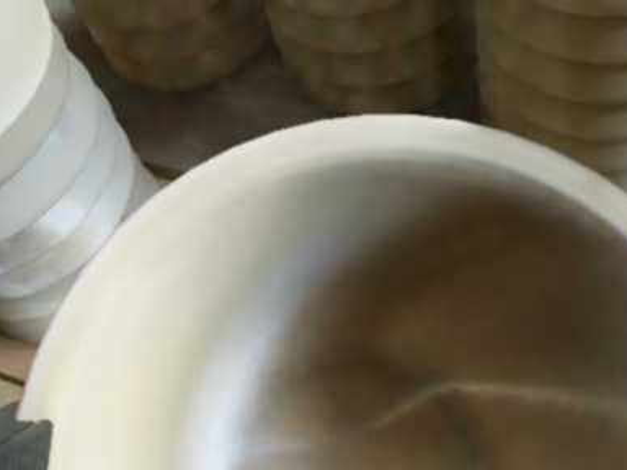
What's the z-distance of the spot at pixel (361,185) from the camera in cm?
9 cm
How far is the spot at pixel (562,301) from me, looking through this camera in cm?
9 cm
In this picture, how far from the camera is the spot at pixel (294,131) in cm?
8 cm
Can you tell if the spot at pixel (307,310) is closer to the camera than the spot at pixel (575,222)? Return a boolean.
false
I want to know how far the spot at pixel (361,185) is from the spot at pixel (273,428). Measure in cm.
4 cm
